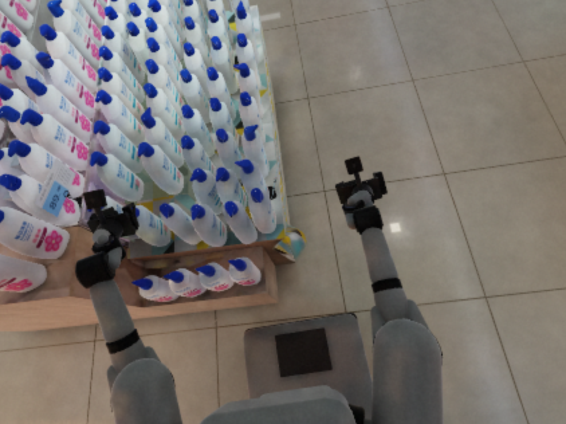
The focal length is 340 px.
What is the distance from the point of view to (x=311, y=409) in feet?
1.349

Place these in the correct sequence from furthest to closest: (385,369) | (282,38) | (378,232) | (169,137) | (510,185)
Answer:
1. (282,38)
2. (510,185)
3. (169,137)
4. (378,232)
5. (385,369)

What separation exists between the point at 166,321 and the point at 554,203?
1.909 metres

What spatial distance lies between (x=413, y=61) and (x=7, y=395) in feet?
9.008

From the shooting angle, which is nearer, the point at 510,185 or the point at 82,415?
the point at 82,415

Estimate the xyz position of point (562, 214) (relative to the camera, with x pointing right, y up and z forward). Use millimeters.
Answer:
(1283, -6, 1616)

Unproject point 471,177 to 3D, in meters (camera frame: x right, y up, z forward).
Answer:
(0.934, 0.173, 1.716)

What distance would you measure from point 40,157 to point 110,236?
0.342 metres

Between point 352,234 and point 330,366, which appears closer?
point 330,366

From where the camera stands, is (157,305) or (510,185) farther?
(510,185)

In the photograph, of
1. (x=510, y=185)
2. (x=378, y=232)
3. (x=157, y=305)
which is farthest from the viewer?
(x=510, y=185)

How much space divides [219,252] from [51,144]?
65.6 cm

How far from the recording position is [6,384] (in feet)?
5.252

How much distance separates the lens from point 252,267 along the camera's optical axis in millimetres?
1093

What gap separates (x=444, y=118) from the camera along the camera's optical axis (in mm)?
1842

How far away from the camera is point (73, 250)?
924mm

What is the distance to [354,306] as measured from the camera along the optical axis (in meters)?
1.568

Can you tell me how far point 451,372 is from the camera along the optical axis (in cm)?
144.8

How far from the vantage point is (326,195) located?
1.762m

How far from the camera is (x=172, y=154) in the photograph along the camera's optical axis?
1094mm

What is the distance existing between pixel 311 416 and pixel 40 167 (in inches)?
35.09

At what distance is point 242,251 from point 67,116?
28.62 inches

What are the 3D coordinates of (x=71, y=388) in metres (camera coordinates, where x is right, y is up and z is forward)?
(-0.981, -0.817, 1.566)
